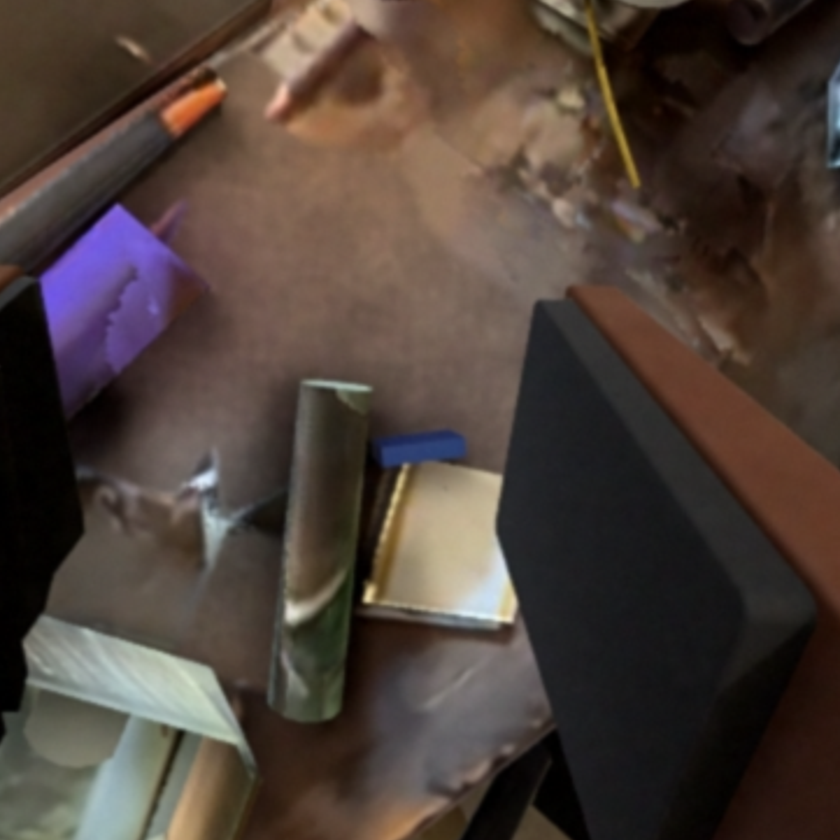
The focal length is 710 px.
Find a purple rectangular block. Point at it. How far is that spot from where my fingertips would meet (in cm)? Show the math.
Where the fingertips would meet: at (295, 415), depth ≈ 6.6 cm
Purple rectangular block: at (131, 289), depth ≈ 13.6 cm
Ahead = object depth - fingertip depth = 13.6 - 6.6 = 7.0 cm
Right of the fingertips ≈ -3.5 cm
Down from the fingertips ≈ -2.0 cm
Distance = √(ahead² + right² + down²) = √(7.0² + (-3.5)² + (-2.0)²) = 8.1 cm
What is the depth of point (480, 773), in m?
0.170
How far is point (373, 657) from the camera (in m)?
0.162
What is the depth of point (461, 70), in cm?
15.2
